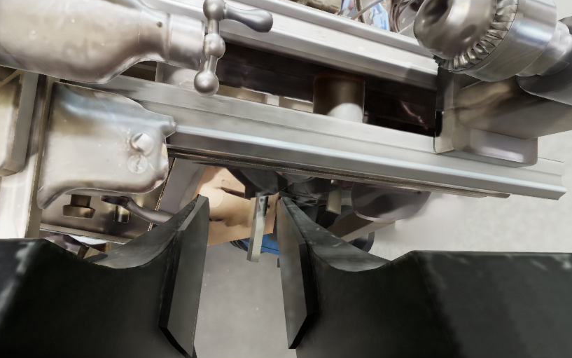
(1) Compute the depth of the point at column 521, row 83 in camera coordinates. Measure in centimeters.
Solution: It's about 25.9 centimeters away.
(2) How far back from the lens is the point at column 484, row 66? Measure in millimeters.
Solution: Maybe 211 millimeters.
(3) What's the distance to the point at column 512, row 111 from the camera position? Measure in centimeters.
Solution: Roughly 29.6 centimeters from the viewpoint.
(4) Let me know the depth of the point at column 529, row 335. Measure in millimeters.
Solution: It's 30 millimeters away.
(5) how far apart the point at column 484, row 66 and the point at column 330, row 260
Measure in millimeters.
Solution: roughly 198 millimeters
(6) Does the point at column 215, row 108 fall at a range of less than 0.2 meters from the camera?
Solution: nope
